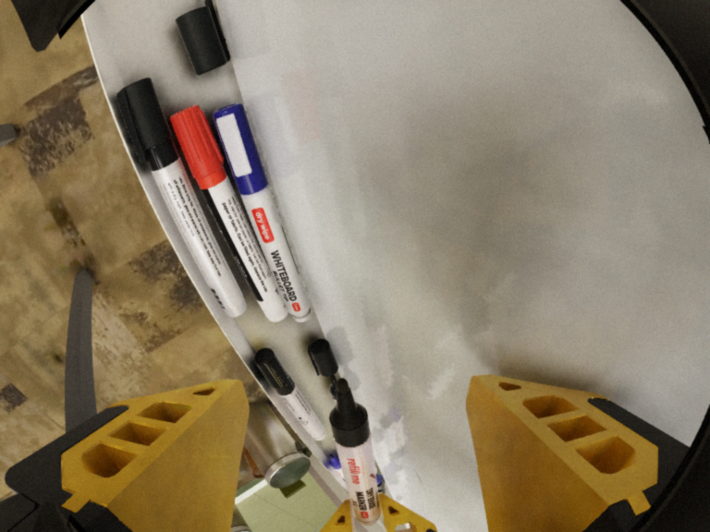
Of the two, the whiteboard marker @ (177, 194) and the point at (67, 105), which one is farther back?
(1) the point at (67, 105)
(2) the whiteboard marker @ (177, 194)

1

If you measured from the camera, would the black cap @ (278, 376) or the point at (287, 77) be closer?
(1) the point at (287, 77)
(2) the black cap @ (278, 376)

1

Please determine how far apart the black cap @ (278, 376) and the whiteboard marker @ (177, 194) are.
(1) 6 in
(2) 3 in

1

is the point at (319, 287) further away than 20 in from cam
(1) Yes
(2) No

2

